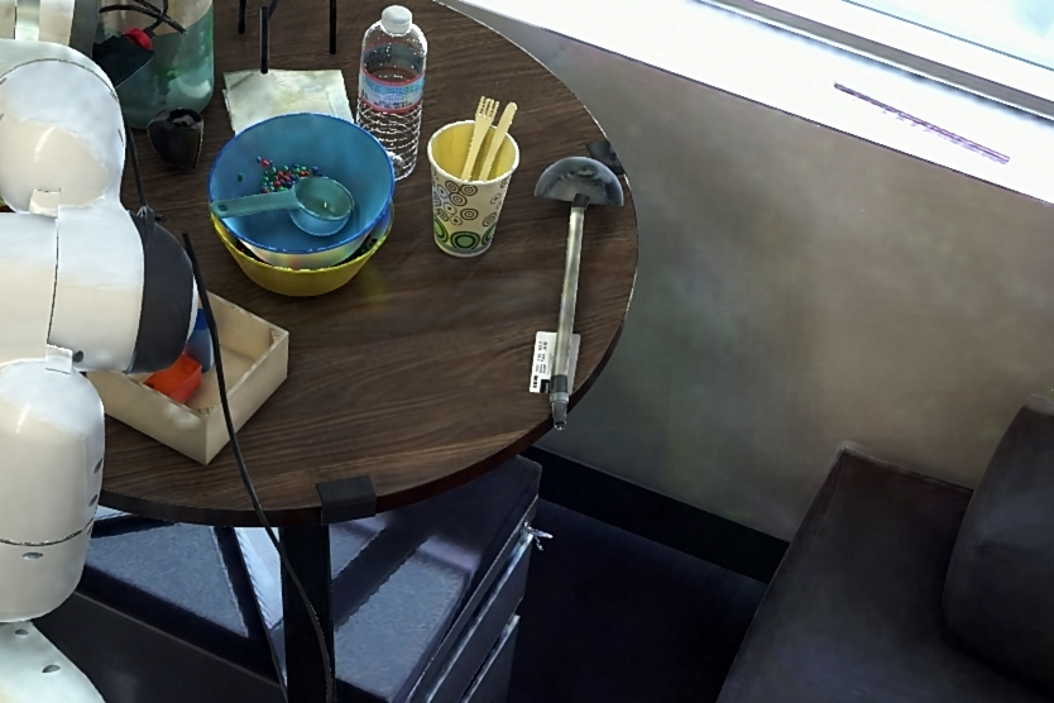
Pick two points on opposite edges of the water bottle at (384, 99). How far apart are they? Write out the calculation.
Actual span ≈ 6.3 cm
Endpoints: (357, 97), (422, 103)
Span in pixels = sqrt((422 - 357)^2 + (103 - 97)^2) = 65 px
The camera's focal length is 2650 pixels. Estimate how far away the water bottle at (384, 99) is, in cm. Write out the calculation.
Distance = focal length * actual span / span in pixels = 2650 * 6.3 / 65 = 256.8 cm
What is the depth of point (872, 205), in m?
3.152
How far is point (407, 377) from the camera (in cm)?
248.8
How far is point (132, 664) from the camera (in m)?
2.907
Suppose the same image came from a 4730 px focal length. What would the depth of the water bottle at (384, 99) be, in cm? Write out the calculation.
Distance = focal length * actual span / span in pixels = 4730 * 6.3 / 65 = 458.4 cm
